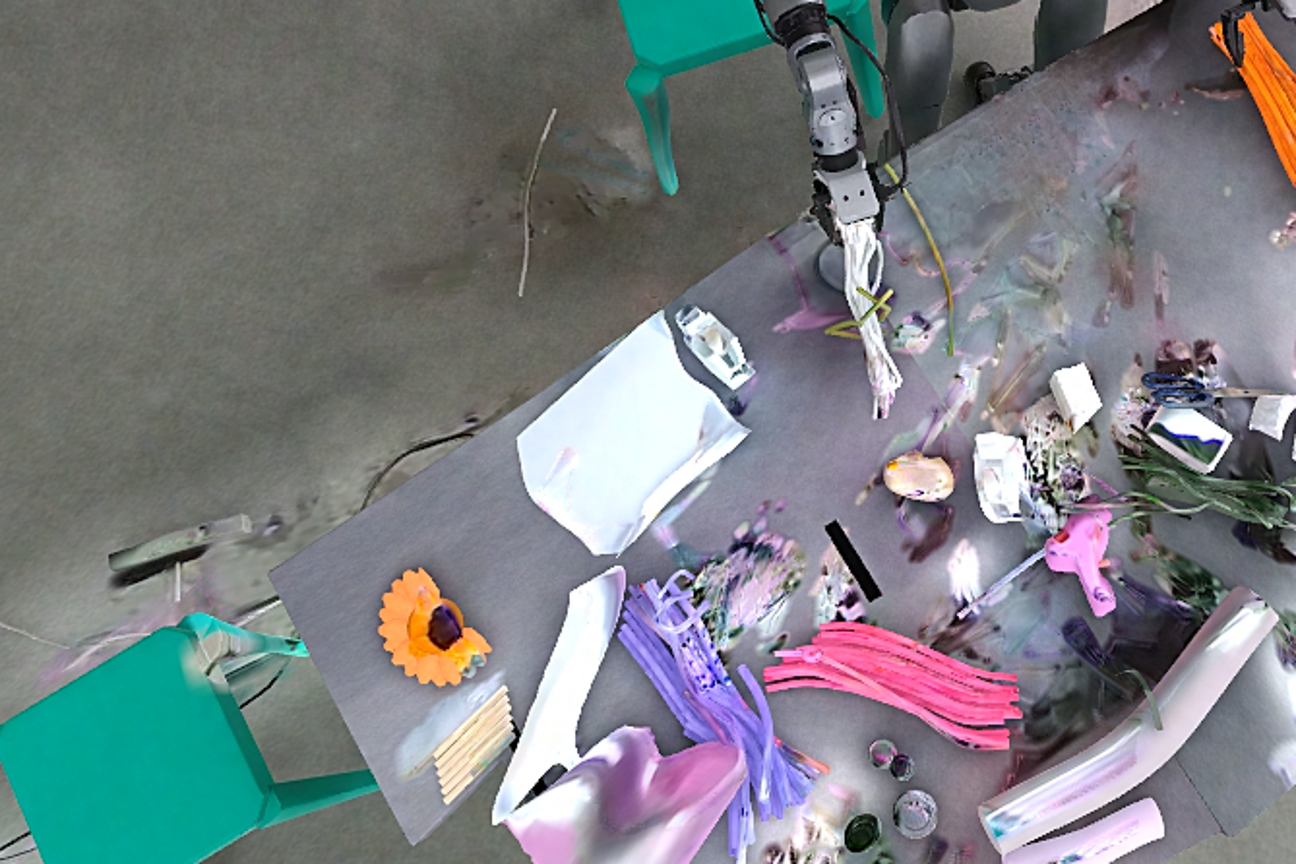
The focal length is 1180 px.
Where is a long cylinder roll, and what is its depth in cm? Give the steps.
Position in the image: (1219, 663)
Opposite edges: (998, 852), (1267, 604)
Apparent span = sqrt((1267 - 998)**2 + (852 - 604)**2) = 366 px
Physical span ~ 41.9 cm
Distance from the camera = focal length * physical span / apparent span = 1180 * 41.9 / 366 = 135.1 cm
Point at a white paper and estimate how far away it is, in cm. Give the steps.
Position in the image: (644, 415)
Opposite edges: (549, 513), (695, 380)
Apparent span = sqrt((695 - 549)**2 + (513 - 380)**2) = 197 px
Physical span ~ 24.8 cm
Distance from the camera = focal length * physical span / apparent span = 1180 * 24.8 / 197 = 148.5 cm
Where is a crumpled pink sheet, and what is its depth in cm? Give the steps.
Position in the image: (603, 843)
Opposite edges: (525, 725), (731, 799)
Apparent span = sqrt((731 - 525)**2 + (799 - 725)**2) = 219 px
Physical span ~ 26.2 cm
Distance from the camera = focal length * physical span / apparent span = 1180 * 26.2 / 219 = 141.2 cm
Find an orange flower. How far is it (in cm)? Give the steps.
Position in the image: (432, 630)
Opposite edges: (388, 593), (460, 676)
Apparent span = sqrt((460 - 388)**2 + (676 - 593)**2) = 110 px
Physical span ~ 13.7 cm
Distance from the camera = focal length * physical span / apparent span = 1180 * 13.7 / 110 = 147.0 cm
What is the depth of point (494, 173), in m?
2.403
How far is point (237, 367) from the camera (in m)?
2.360
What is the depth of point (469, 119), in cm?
243.1
